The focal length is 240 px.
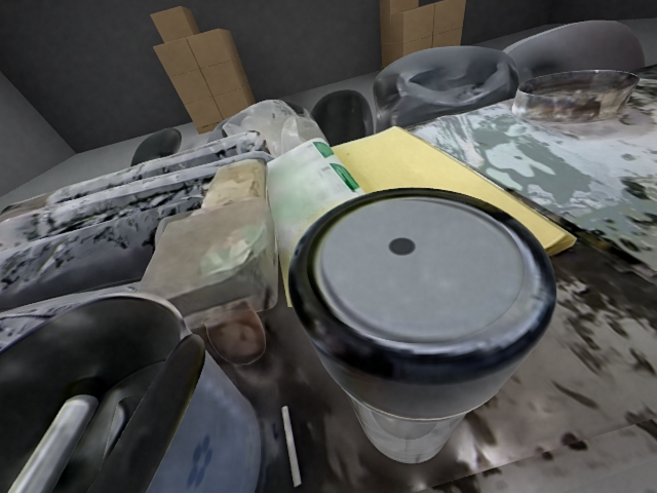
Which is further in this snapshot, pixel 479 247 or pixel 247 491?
pixel 247 491

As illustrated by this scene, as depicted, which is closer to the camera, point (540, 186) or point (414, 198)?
point (414, 198)

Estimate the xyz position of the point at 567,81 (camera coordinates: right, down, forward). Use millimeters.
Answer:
(548, -378, 548)

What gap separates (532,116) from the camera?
19.55 inches

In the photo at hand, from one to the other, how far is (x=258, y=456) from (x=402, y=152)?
1.730 ft

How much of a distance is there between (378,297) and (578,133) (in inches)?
23.87

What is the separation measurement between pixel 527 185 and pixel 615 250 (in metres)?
0.138

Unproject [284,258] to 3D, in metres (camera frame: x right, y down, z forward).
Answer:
(-0.058, 0.016, 0.315)

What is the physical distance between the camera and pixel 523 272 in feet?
0.198

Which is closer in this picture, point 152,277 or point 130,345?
point 130,345

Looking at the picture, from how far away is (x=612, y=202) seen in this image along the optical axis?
0.967ft

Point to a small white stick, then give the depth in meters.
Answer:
(290, 437), 0.191 meters

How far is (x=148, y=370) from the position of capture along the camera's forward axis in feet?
0.621

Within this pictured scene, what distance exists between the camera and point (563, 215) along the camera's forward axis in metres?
0.296

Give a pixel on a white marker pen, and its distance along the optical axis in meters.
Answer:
(51, 466), 0.124 meters

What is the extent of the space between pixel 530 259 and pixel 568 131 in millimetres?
578

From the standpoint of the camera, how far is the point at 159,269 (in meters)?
0.258

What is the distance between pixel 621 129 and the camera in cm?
40.7

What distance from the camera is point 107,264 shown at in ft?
1.512
